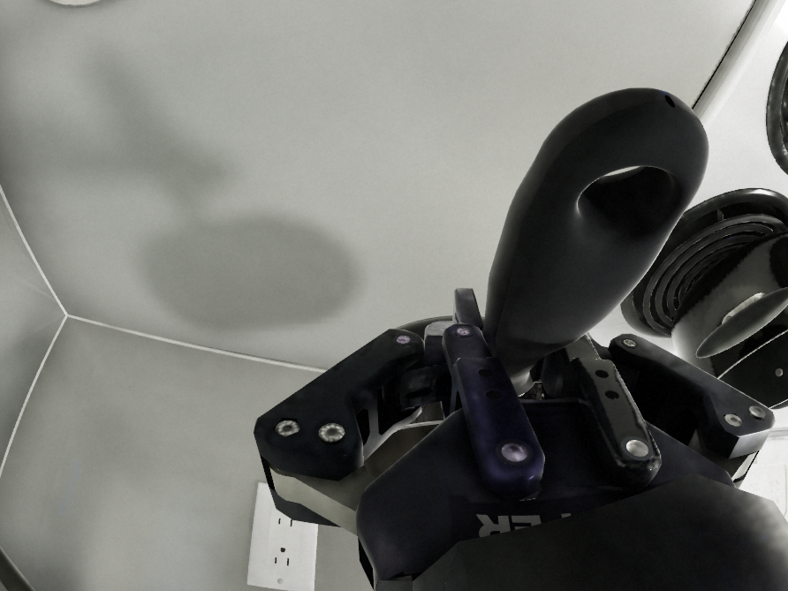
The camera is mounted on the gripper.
How should I move — left/right, up/down — so the gripper aims at the black cooking pot at pixel column 746, row 330? -> 8.4 inches to the right, 1.9 inches down
How far forward along the gripper's pointing direction does the black cooking pot at pixel column 746, row 330 sit relative to the gripper's fingertips? -> 2.5 inches
